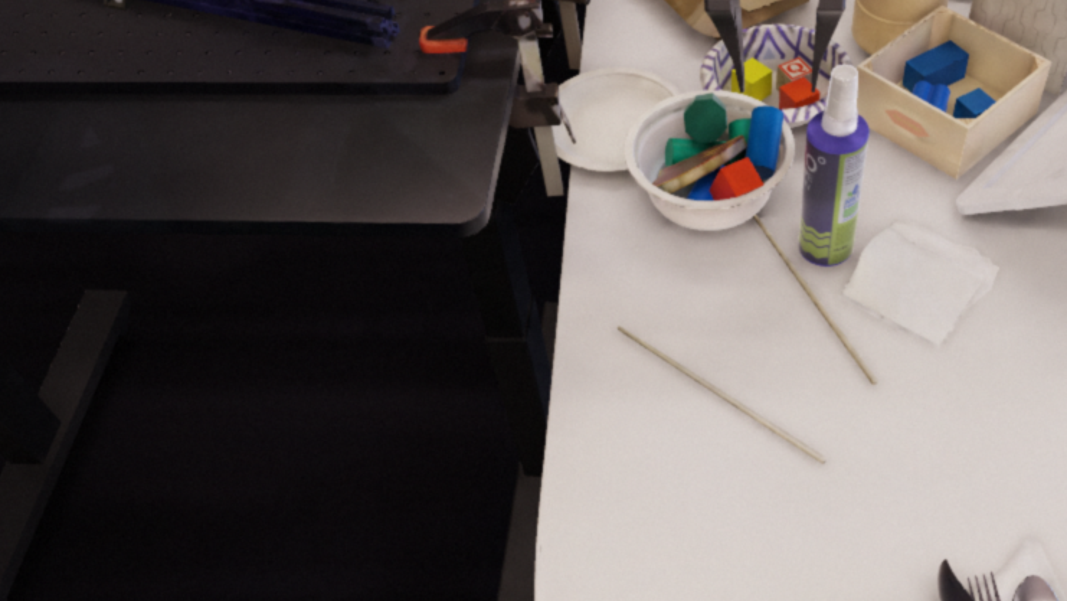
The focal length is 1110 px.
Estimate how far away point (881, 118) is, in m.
1.076
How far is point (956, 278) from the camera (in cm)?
97.5
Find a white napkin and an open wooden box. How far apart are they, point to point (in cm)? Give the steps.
White napkin: pixel (926, 281), depth ≈ 97.3 cm
Open wooden box: pixel (1002, 64), depth ≈ 109.3 cm
Difference in the image plane ≈ 25.0 cm
Depth difference = 109.3 − 97.3 = 12.0 cm
Distance = √(difference in the image plane² + depth difference²) = √(25.0² + 12.0²) = 27.7 cm
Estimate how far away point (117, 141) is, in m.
0.899
